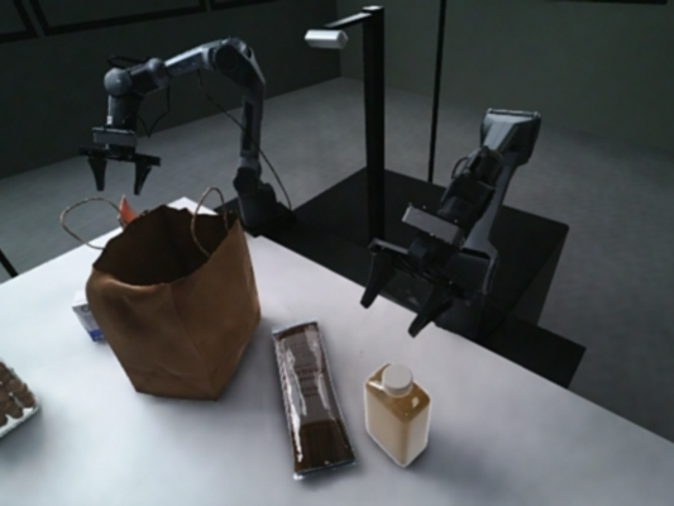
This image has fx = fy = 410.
(1) Camera-to-long flat packet seen at (311, 447) range? No need to be exact.
Solution: 0.60 m
(2) When you look at this picture and think about how far things are from the camera, which would you say is nearer, the brown paper bag seen at (170, 320) or the surface at (476, 281)?
Solution: The brown paper bag seen at (170, 320)
(3) What's the spatial distance between the brown paper bag seen at (170, 320) and the long flat packet seen at (311, 447)? No need to be exact.
Solution: 0.27 m
(4) how far is it the surface at (163, 330) to the surface at (239, 335)
No need to be exact.
Solution: 0.14 m
(5) Is the surface at (163, 330) located more distant from the camera compared to the surface at (363, 191)?
Solution: No
(6) Looking at this photo, would you say the surface at (239, 335) is nearer to the camera than the surface at (625, 505)?
Solution: No
(7) What distance separates the surface at (111, 306) from the camera? No need to be exact.
Solution: 0.59 m
